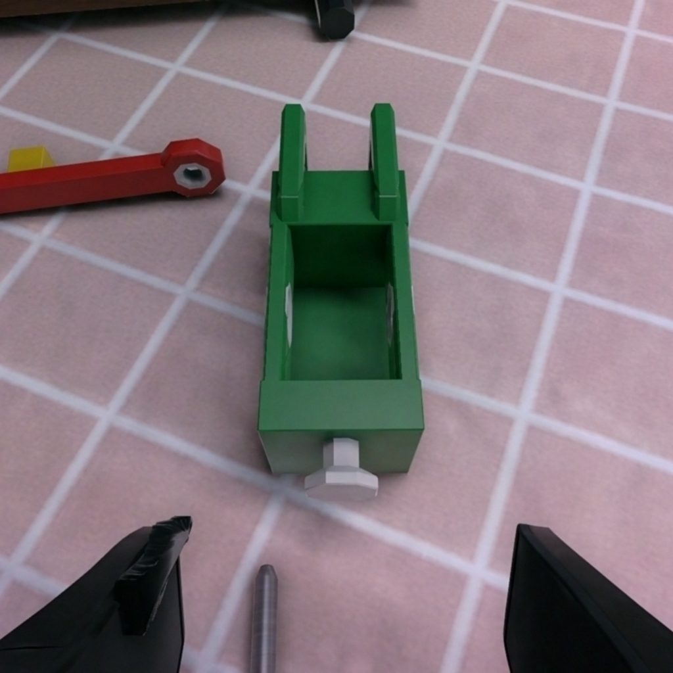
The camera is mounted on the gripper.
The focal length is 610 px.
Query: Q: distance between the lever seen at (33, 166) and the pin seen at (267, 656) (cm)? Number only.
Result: 14.6
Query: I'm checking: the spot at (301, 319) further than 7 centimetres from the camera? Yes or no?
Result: Yes
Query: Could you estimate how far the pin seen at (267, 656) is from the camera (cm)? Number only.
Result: 11.9
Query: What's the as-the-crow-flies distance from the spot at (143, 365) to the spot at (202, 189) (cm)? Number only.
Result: 5.6
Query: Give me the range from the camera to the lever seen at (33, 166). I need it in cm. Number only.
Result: 17.5
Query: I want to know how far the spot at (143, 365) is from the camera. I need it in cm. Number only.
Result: 15.7
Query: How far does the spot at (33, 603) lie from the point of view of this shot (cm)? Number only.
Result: 13.0
